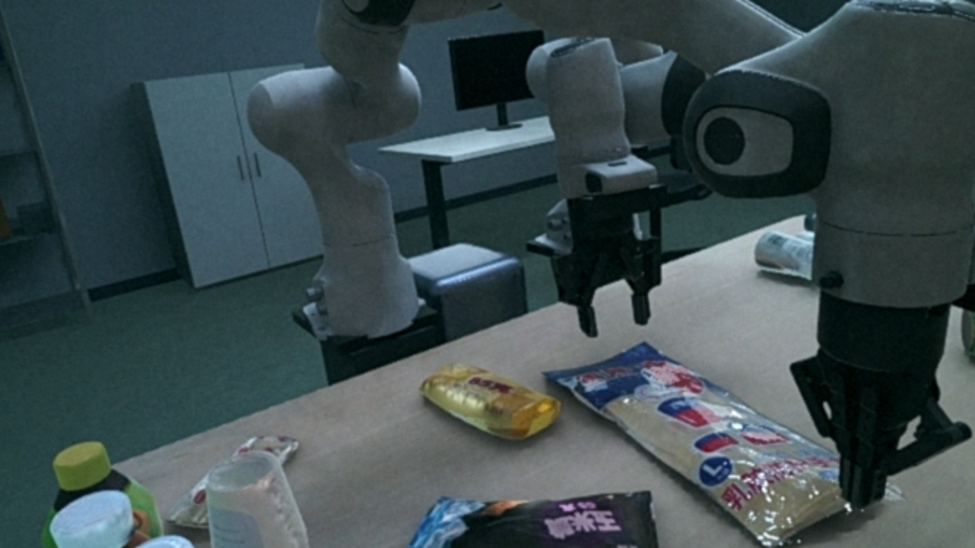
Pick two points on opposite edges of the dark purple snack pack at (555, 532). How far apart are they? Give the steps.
Physical span ≈ 20.1 cm
Edge pixels: (415, 532), (656, 532)
Apparent span = 656 − 415 = 241 px
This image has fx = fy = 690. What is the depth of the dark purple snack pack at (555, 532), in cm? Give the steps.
Depth = focal length × physical span ÷ apparent span = 690 × 20.1 ÷ 241 = 57.5 cm
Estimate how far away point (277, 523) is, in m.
0.467
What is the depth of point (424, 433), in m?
0.771
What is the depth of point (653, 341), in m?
0.932
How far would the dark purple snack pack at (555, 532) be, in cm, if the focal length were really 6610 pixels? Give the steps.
Depth = focal length × physical span ÷ apparent span = 6610 × 20.1 ÷ 241 = 551.3 cm
